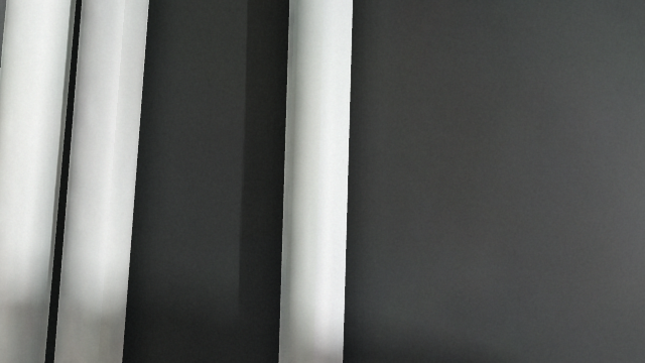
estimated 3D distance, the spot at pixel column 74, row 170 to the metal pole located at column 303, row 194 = 34 mm.
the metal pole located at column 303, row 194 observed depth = 86 mm.
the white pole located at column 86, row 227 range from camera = 87 mm.
